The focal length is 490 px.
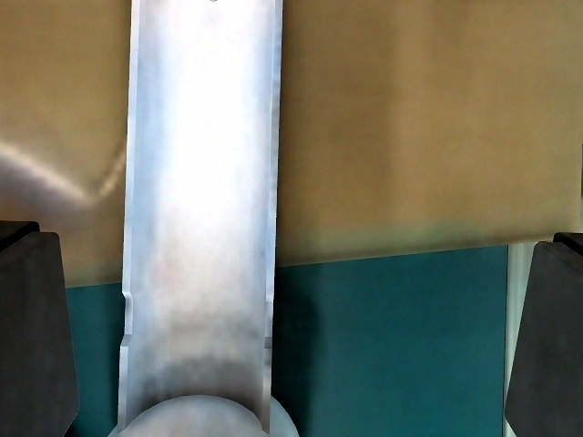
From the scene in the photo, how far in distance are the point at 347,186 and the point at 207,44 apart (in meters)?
0.050

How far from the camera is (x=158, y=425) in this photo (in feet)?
0.335

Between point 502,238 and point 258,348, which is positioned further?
point 502,238

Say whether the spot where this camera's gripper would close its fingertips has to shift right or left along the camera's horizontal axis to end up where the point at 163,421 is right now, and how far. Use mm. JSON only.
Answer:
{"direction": "left", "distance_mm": 27}

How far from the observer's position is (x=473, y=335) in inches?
5.66

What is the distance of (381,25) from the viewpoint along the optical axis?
127 millimetres

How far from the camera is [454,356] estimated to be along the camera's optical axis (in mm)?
144

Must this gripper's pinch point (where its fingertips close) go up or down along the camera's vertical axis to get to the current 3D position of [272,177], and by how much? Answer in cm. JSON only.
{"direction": "up", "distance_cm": 2.4}

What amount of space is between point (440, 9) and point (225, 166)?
0.224ft

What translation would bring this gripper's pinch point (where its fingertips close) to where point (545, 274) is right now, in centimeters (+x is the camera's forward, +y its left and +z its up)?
(-0.7, -3.0, 0.8)

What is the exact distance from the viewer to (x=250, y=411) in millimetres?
117

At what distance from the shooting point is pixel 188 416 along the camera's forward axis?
0.106 m

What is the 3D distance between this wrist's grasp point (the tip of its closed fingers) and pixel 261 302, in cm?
5.1

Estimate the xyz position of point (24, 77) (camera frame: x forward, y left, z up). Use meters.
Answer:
(0.124, 0.067, 0.035)

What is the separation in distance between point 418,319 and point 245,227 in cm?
5.9

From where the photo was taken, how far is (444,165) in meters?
0.133

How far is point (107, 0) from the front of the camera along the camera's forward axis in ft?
0.402

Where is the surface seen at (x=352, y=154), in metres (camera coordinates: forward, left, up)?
(0.131, -0.016, 0.017)

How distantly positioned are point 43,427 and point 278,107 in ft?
0.252

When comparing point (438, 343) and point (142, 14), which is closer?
point (142, 14)

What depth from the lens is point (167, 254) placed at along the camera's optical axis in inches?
4.66

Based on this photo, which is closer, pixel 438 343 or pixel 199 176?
pixel 199 176

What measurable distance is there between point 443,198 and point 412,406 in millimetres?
62

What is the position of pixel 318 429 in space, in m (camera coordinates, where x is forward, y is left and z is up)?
(0.145, -0.008, -0.062)

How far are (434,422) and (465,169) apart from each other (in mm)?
75
